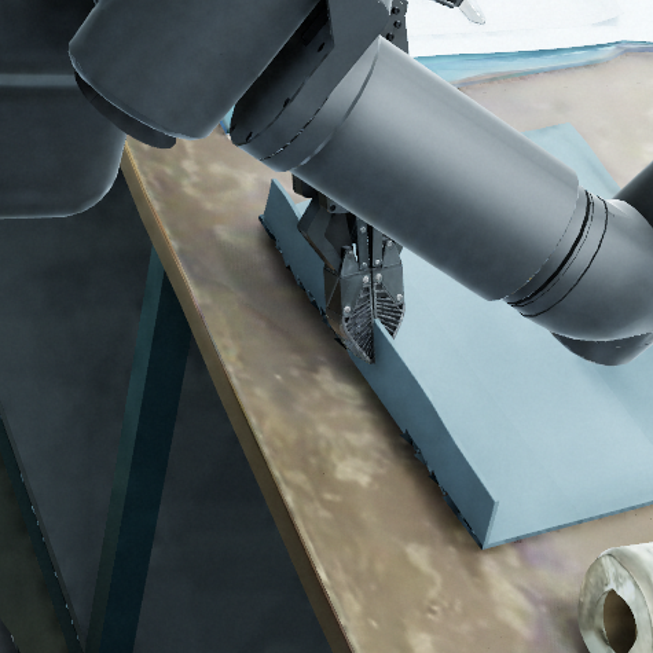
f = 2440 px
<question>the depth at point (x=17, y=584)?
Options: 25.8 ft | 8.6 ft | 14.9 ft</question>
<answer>8.6 ft</answer>
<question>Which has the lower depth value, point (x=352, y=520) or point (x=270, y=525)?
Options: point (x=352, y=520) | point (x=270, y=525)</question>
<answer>point (x=352, y=520)</answer>
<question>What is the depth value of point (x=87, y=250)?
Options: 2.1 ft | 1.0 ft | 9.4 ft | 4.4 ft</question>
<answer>9.4 ft</answer>
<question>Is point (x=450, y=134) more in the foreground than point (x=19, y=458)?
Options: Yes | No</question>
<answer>Yes</answer>
